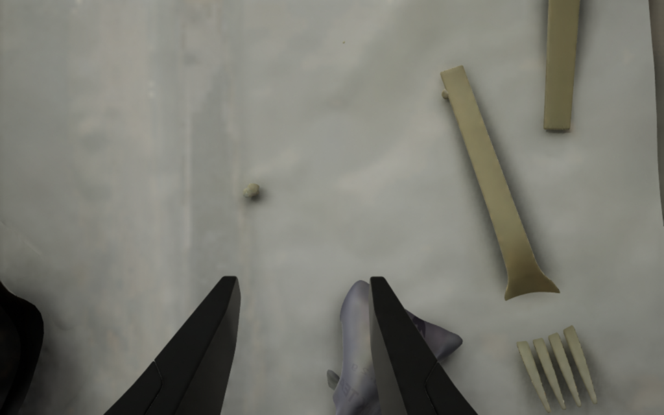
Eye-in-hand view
How far apart, point to point, are the beige utensil @ (556, 95) and the fork @ (521, 270) (inches)? Format: JSON
=> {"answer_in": 2.9}
Is distance camera to the beige utensil @ (556, 95) smaller than 20 inches? Format: JSON
=> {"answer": true}
The fork @ (521, 270) — depth (inches)? Format: JSON
=> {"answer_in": 7.6}
Depth of pixel (558, 310) from the viewer (inches)? Format: JSON
=> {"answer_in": 7.7}
Find the depth of pixel (26, 7). Give it in inches. Format: JSON
=> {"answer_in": 9.7}
Camera distance of pixel (391, 164) (inches)? Format: JSON
=> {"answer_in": 8.3}
